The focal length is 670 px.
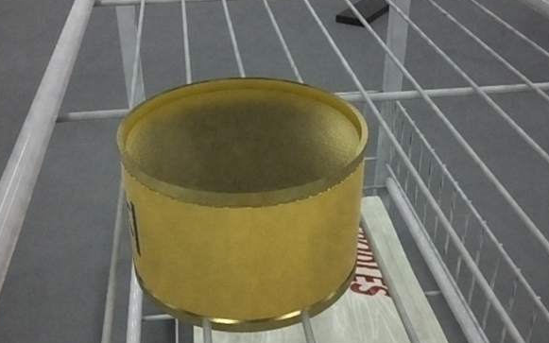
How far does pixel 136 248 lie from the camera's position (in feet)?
0.550

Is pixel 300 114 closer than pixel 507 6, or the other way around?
pixel 300 114

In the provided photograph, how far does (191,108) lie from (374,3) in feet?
4.192

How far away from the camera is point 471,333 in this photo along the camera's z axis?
502 millimetres

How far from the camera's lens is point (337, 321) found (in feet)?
1.578

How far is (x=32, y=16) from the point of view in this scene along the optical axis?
1.399 metres

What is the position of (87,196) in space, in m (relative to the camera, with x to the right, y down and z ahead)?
(-0.226, 0.030, 0.805)

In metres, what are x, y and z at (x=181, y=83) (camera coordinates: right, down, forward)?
(-0.151, -0.144, 1.091)

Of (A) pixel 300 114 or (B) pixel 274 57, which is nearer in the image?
(A) pixel 300 114

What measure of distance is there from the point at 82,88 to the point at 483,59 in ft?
2.236

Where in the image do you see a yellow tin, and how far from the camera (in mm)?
[260,250], 149 mm

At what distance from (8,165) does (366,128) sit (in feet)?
0.381

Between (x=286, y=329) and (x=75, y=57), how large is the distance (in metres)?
0.259

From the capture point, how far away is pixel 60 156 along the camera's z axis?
88.8 centimetres

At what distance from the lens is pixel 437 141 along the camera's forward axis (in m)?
0.915

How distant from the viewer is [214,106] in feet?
0.601

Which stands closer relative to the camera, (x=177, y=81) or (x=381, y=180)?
(x=381, y=180)

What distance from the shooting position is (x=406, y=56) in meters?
1.183
